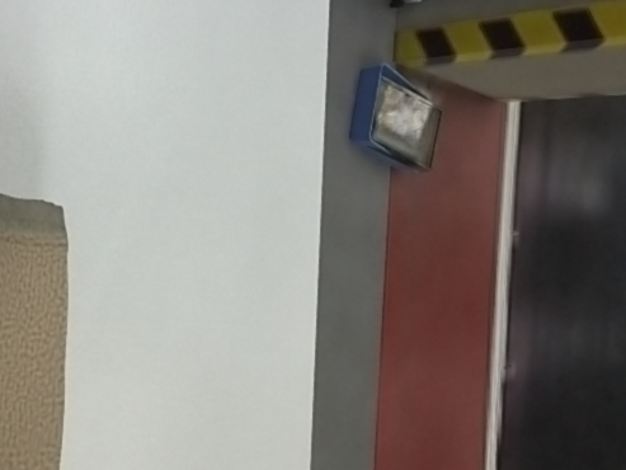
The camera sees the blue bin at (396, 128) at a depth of eighty-three inches.
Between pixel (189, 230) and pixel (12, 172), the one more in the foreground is pixel (12, 172).
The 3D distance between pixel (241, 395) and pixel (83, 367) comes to five inches.
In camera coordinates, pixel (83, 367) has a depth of sixteen inches.
